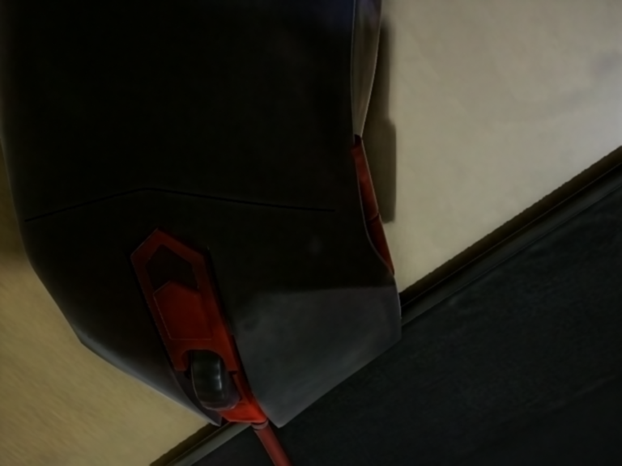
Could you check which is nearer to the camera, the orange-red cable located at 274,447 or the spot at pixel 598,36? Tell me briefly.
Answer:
The spot at pixel 598,36 is closer.
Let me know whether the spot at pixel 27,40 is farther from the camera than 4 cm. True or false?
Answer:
true
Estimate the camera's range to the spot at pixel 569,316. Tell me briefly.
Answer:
13.2 cm, roughly.
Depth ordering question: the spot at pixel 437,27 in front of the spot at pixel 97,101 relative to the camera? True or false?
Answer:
false
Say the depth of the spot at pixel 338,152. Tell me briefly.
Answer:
About 9.5 cm.
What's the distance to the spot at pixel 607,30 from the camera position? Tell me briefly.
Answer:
It's about 11.0 cm away.
